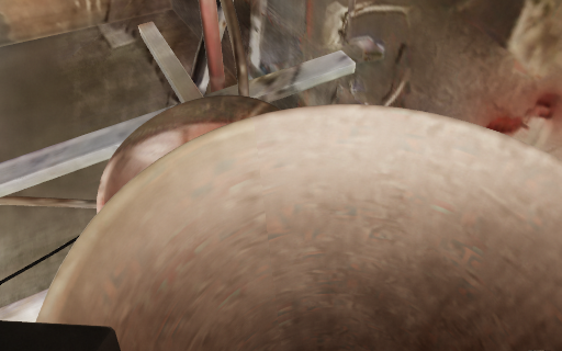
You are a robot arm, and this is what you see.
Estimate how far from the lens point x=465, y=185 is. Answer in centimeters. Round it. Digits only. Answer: 31
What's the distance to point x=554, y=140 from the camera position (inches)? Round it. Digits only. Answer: 37
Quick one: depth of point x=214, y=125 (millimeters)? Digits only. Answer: 578
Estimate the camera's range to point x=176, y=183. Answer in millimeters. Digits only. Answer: 276
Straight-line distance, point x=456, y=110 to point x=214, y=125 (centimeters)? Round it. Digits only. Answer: 83
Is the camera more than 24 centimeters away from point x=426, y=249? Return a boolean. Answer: True
